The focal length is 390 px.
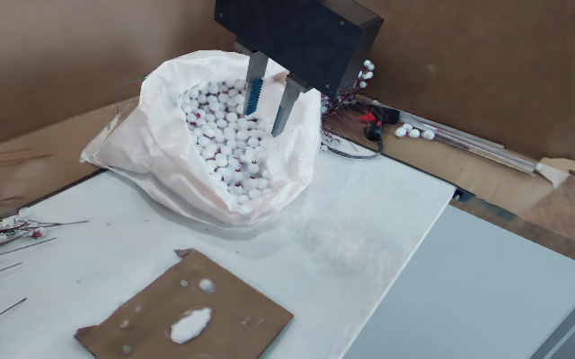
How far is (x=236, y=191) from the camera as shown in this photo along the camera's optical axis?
0.489 metres

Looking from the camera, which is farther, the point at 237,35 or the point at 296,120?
the point at 296,120

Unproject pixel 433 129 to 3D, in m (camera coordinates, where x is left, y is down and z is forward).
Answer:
(-0.276, -0.094, 0.730)

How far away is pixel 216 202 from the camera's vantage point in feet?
1.446

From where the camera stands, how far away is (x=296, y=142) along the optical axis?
522mm

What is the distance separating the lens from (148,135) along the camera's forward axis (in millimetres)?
447

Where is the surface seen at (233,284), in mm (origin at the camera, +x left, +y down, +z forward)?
(60, 115, 424)

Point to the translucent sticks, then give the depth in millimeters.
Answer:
(499,156), 665 millimeters

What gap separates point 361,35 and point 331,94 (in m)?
0.062

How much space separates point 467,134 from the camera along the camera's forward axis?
2.382 ft

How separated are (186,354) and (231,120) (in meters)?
0.337

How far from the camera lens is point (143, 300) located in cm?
39.9

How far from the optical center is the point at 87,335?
36.5cm

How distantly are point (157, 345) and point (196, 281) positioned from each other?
78 mm

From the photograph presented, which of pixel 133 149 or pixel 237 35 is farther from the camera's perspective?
pixel 133 149

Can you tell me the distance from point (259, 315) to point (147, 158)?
0.725ft

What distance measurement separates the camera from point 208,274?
0.432 meters

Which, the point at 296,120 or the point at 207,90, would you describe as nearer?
the point at 296,120
